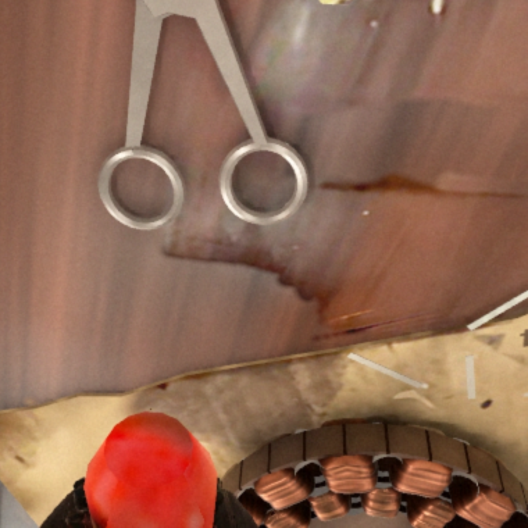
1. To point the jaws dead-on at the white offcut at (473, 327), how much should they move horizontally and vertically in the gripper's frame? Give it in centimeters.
right: 10.1 cm; down: 7.0 cm
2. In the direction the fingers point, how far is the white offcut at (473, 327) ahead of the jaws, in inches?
6.5 in
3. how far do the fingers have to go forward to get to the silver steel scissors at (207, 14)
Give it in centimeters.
13.6 cm
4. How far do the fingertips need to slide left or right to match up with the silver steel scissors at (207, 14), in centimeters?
right: 1.0 cm
